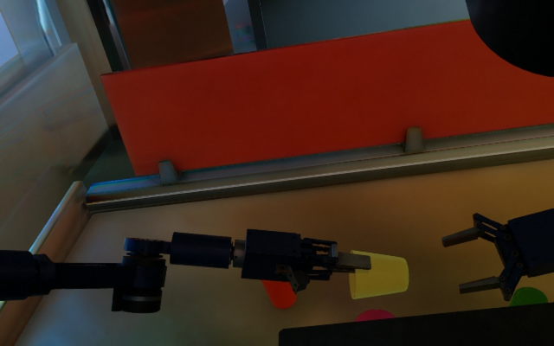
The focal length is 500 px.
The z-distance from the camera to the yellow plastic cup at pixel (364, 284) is 76.3 centimetres.
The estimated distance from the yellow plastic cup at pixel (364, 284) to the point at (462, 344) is 58.0 centimetres.
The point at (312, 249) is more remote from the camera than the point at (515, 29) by 63.5 centimetres.
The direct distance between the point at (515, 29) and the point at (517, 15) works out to 0.4 centimetres.
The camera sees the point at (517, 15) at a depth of 9.4 centimetres.
